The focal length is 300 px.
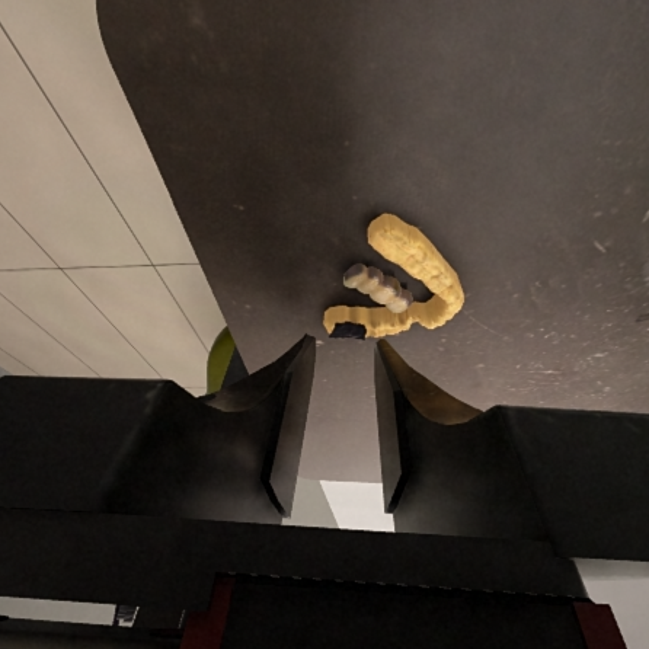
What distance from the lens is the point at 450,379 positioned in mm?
208

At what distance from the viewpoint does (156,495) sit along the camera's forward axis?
3.8 cm

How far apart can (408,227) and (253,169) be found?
61 millimetres

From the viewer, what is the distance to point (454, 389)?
21.9 centimetres

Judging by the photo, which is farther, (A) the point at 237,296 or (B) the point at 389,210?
(A) the point at 237,296

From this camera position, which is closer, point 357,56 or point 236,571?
point 236,571

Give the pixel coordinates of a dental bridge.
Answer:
(381, 291)

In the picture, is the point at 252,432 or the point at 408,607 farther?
the point at 252,432

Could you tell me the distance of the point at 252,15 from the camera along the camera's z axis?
2.60 inches

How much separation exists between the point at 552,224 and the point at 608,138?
3.2 cm

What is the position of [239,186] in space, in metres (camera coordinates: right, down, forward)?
(-0.031, -0.053, 0.107)

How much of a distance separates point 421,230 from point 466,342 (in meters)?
0.086

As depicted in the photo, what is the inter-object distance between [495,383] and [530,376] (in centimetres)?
2.2

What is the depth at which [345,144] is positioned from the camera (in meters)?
0.090

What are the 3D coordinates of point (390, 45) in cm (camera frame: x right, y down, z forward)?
(1.8, -7.5, 6.8)

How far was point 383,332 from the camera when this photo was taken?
0.154 m

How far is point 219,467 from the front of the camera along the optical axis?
0.054m

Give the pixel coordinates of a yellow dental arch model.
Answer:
(395, 240)

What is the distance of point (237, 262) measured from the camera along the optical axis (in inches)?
5.44
